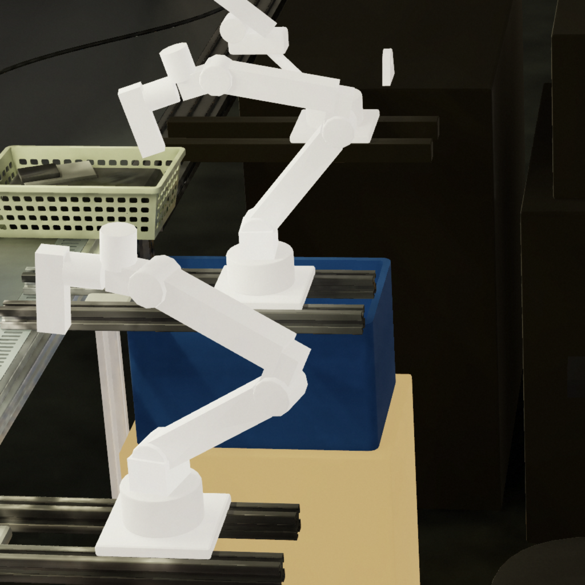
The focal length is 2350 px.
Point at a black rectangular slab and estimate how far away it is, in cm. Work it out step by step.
Location: (32, 171)
Endpoints: (19, 176), (58, 170)
Size in pixels = √((58 − 19)² + (176 − 170)²) = 39 px
Physical size ≈ 5.6 cm
Distance = focal length × physical size ÷ size in pixels = 2350 × 5.6 ÷ 39 = 337.4 cm
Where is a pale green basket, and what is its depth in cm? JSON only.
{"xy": [178, 155], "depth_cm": 340.6}
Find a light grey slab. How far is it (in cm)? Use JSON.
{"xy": [82, 173], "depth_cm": 339.8}
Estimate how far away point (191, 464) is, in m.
3.243
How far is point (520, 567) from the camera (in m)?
2.986
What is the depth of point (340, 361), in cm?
316.7
